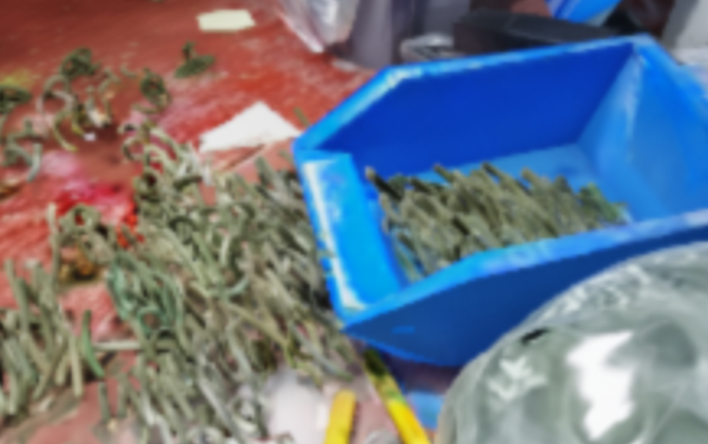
farther item, the spot at pixel 706,412 vs the spot at pixel 624,164 ... The spot at pixel 624,164.
distance from camera to the spot at pixel 562,161 ... 0.317 m.
the spot at pixel 520,311 depth from viewpoint ... 0.209 m.
estimated depth of the spot at pixel 311,275 ... 0.245 m.
camera-to-spot at pixel 572,17 distance ... 0.319 m.
